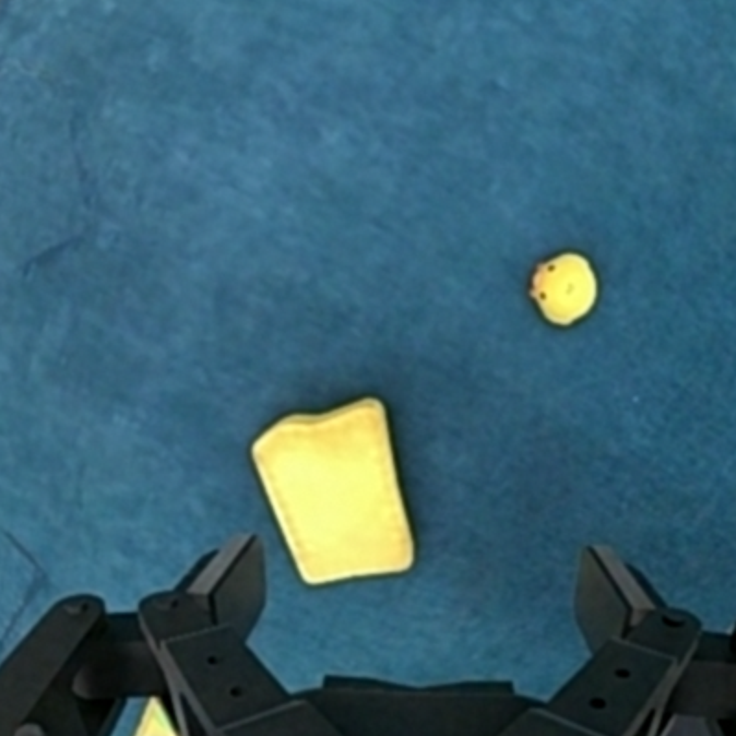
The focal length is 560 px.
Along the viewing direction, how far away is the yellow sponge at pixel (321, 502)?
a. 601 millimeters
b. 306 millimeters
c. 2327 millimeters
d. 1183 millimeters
b
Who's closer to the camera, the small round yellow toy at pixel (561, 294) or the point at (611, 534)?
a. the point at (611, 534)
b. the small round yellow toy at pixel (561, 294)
b
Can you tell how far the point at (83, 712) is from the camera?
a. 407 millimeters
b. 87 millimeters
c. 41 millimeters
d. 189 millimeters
b
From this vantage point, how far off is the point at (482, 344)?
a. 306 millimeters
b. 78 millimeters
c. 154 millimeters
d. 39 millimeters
a
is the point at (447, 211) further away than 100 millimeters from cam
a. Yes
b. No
a
